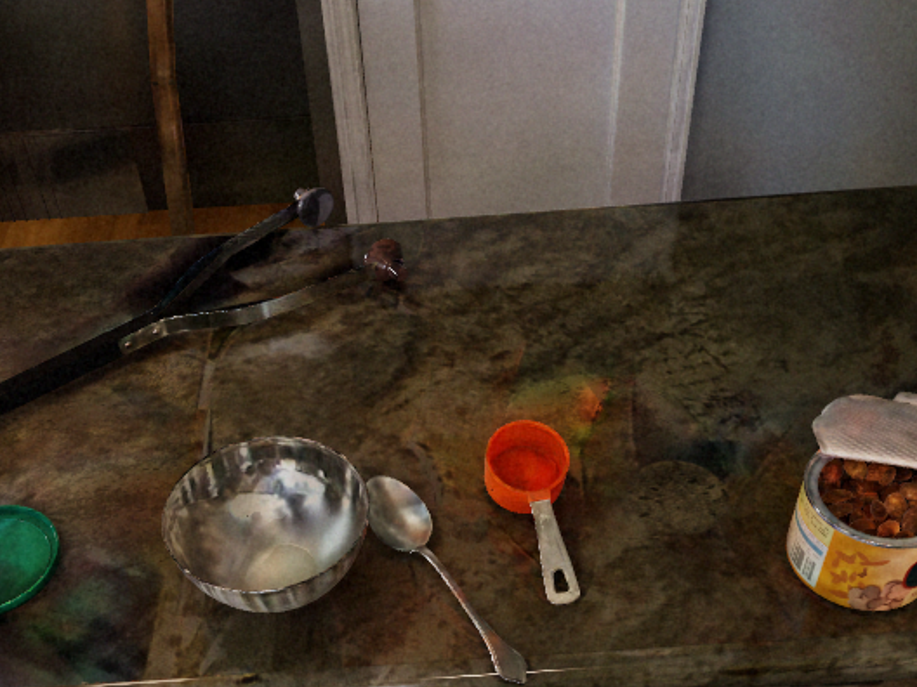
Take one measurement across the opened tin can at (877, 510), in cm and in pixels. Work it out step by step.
True span ≈ 14.1 cm
Edges: (854, 608), (905, 392)
Apparent span = sqrt((905 - 854)^2 + (608 - 392)^2) = 222 px
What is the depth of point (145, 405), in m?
0.81
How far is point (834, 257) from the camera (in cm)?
88.7
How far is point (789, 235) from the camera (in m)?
0.91
